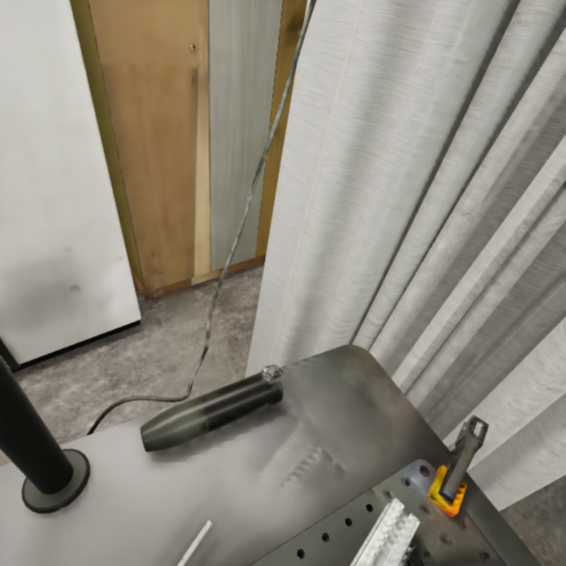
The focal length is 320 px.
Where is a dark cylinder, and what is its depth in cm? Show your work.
Pixel: (227, 409)
Endpoints: (142, 440), (282, 380)
Size in the image = sqrt((282 - 142)**2 + (440 - 380)**2) = 152 px
True size ~ 15.0 cm
Distance = focal length * true size / size in the image = 320 * 15.0 / 152 = 31.6 cm
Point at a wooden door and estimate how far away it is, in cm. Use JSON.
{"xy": [141, 56], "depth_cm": 102.8}
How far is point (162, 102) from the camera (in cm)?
114.4
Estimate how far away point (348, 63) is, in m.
0.547
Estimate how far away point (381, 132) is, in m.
0.576
